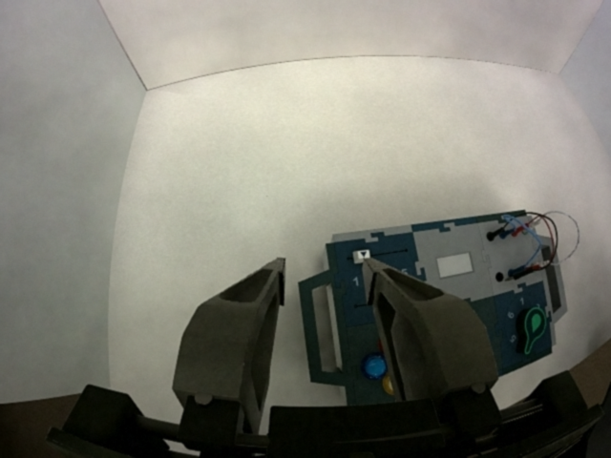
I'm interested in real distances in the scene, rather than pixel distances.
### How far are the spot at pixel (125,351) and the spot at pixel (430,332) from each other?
roughly 18.4 inches

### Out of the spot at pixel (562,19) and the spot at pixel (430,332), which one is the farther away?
the spot at pixel (562,19)

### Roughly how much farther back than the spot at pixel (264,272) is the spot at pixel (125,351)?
roughly 10.0 inches

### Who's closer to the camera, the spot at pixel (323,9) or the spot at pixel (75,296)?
the spot at pixel (75,296)

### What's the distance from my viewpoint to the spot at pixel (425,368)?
roughly 2.9 inches

